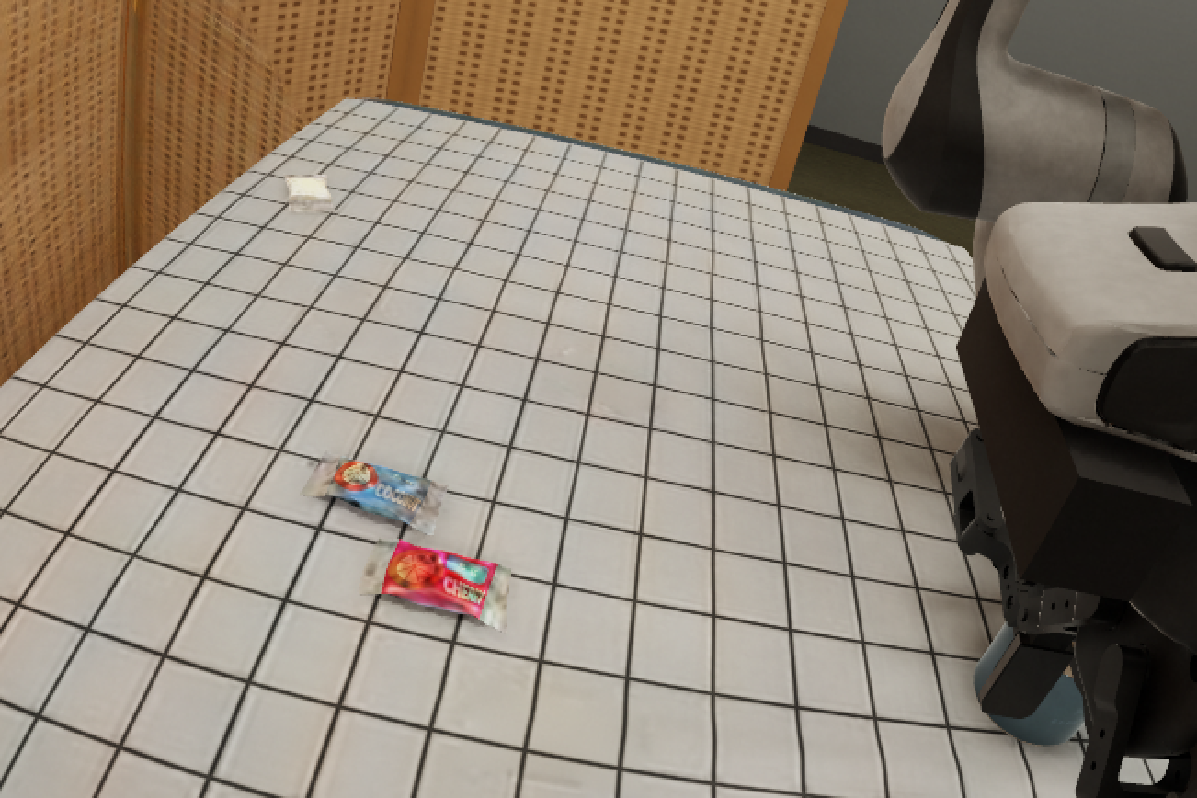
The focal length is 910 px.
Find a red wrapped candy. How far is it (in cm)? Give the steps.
Pixel: (412, 583)
Edges: (365, 562), (507, 599)
Apparent span = √((507 − 365)² + (599 − 562)²) = 147 px
Physical span ≈ 6.7 cm
Depth = focal length × physical span / apparent span = 910 × 6.7 / 147 = 41.5 cm
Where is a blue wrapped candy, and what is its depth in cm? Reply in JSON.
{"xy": [412, 497], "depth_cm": 42.6}
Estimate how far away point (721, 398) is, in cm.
58.6
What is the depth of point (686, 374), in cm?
59.9
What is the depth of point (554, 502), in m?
0.461
